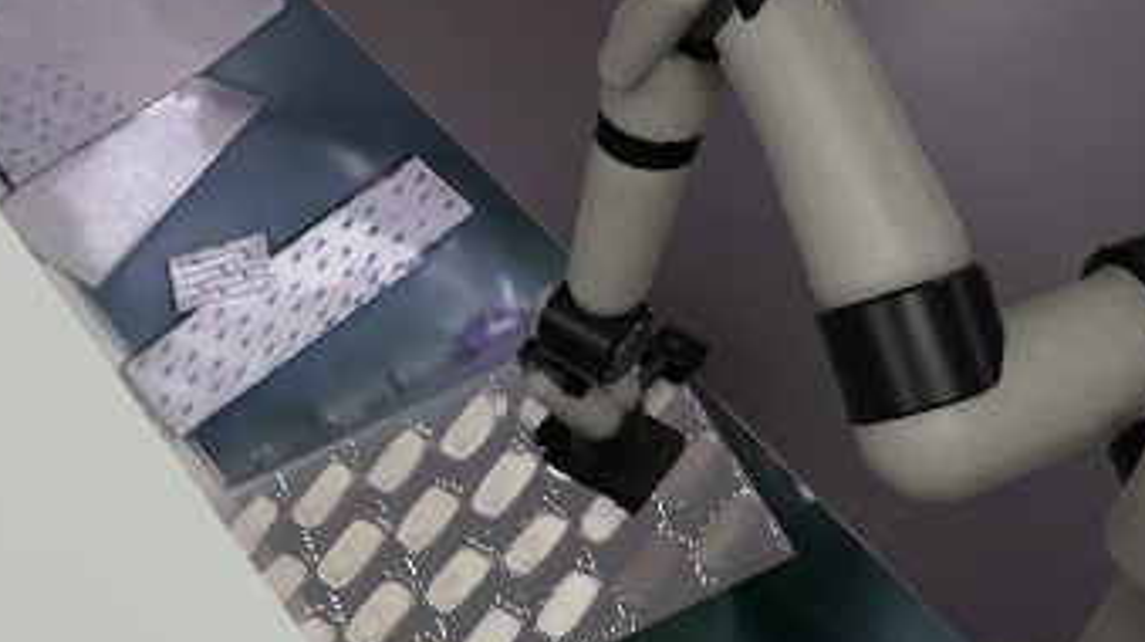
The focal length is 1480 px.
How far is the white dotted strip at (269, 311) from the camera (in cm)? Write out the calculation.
Real span: about 36.5 cm
Opposite edges: (145, 403), (445, 184)
Span in pixels = sqrt((445 - 145)^2 + (403 - 184)^2) = 371 px
Depth = focal length * real span / span in pixels = 1480 * 36.5 / 371 = 145.6 cm
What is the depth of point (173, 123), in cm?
157.6
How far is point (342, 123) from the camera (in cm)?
154.0
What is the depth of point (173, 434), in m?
1.385
